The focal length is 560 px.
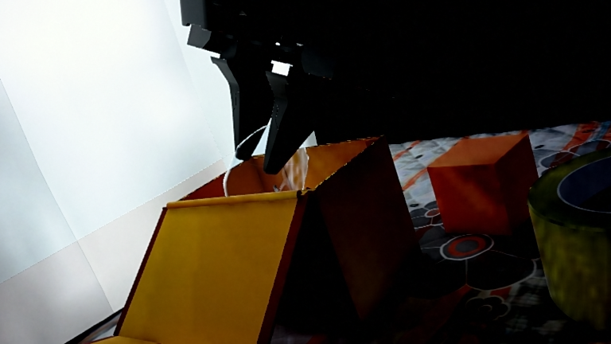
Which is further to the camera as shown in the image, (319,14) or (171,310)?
(319,14)

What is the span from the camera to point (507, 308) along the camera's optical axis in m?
0.33

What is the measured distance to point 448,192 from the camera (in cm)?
42.5

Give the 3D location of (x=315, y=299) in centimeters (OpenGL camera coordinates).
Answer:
(0.6, -8.2, -35.6)

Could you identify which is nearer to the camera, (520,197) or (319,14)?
(319,14)

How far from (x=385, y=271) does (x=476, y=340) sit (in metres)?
0.08

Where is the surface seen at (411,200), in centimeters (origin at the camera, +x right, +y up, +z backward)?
(10.2, -2.7, -53.5)

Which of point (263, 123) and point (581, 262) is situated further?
point (263, 123)

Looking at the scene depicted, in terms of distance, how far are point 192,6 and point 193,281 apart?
16.9 centimetres

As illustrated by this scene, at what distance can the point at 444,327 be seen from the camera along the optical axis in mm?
330

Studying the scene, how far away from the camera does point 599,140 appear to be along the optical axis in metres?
0.52

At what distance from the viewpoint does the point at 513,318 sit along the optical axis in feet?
1.03

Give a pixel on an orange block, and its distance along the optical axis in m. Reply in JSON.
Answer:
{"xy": [496, 170], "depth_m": 0.389}

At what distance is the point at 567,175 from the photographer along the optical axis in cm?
32.0

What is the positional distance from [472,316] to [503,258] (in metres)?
0.07

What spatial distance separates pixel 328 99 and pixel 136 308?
19.0 centimetres

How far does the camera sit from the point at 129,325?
1.183 feet

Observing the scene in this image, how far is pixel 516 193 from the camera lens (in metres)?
0.41
